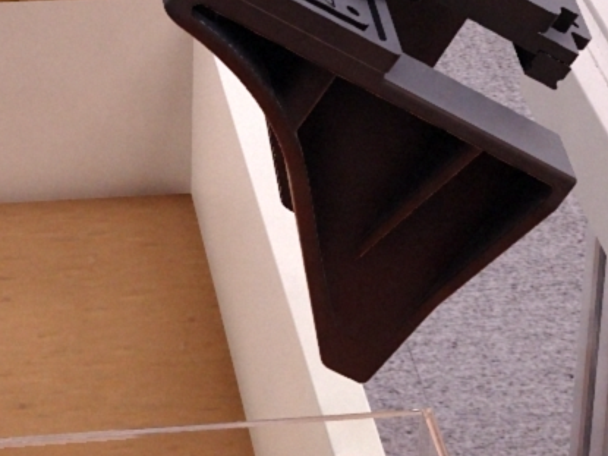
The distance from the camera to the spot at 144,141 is 119 centimetres.
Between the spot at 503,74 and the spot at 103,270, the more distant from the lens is the spot at 503,74.
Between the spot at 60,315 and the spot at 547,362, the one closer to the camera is the spot at 60,315.
